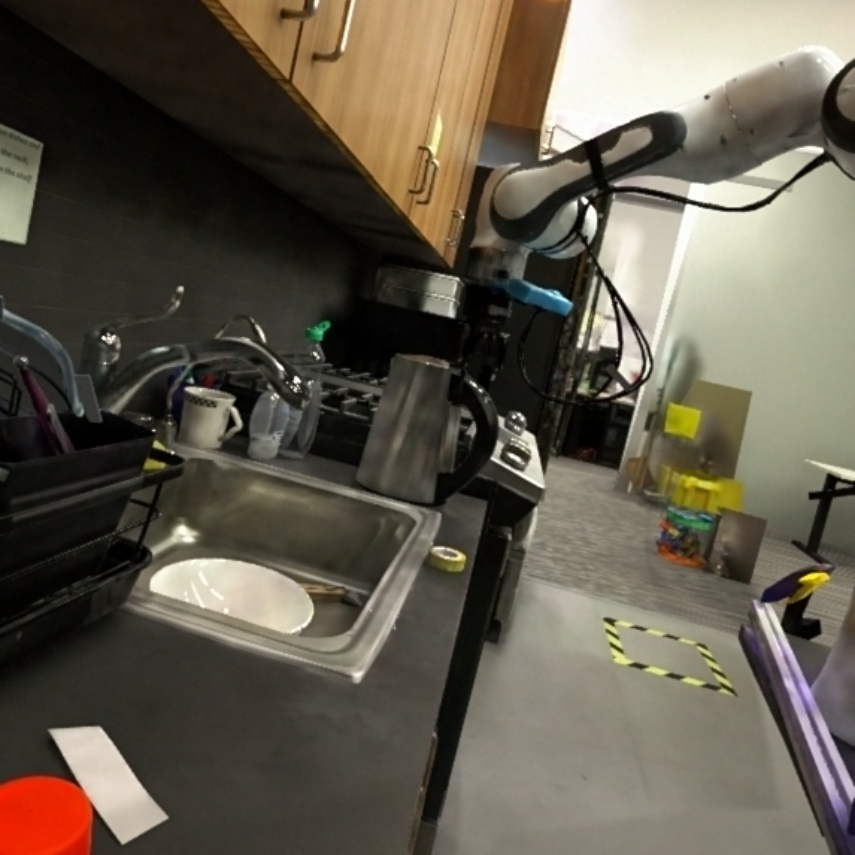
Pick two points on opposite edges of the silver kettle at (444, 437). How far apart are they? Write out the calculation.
Physical span ≈ 19.7 cm
Opposite edges: (374, 417), (493, 452)
Span in the image = √((493 − 374)² + (452 − 417)²) = 124 px
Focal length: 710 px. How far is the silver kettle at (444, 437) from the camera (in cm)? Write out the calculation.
Depth = focal length × physical span / span in the image = 710 × 19.7 / 124 = 112.8 cm
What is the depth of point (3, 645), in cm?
41.9
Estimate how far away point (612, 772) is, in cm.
205.6
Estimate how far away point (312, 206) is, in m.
1.811
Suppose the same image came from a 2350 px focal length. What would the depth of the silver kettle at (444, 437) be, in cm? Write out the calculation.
Depth = focal length × physical span / span in the image = 2350 × 19.7 / 124 = 373.3 cm
